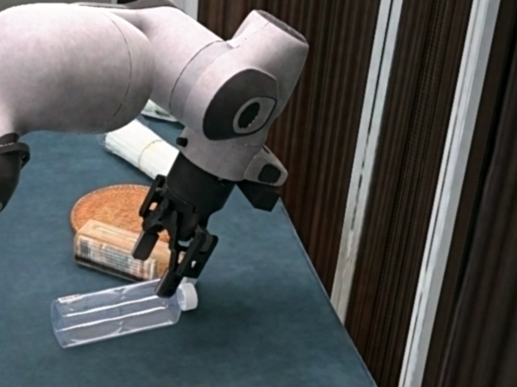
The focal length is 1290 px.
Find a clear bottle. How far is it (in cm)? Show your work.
Location: (110, 307)
Edges: (52, 325), (183, 296)
Size in the image = √((183 − 52)² + (325 − 296)²) = 134 px
Real size ≈ 16.1 cm
Distance from the camera = focal length × real size ÷ size in the image = 1290 × 16.1 ÷ 134 = 155.0 cm
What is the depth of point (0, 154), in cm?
102.0
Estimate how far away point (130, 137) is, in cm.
183.7
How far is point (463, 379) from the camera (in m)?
1.410
